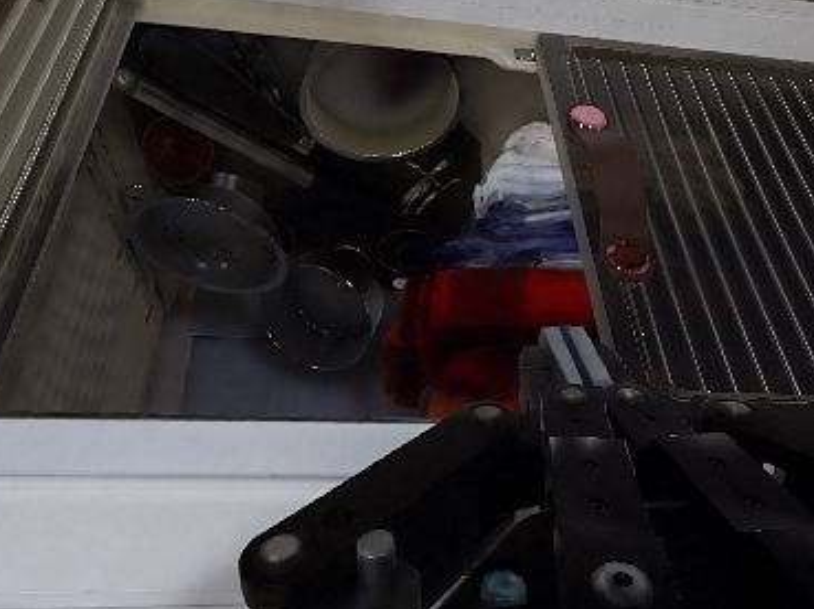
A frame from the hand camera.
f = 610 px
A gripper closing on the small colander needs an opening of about 9.3cm.
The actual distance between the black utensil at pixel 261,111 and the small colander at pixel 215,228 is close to 11.4cm.
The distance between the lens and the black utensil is 33.7cm.
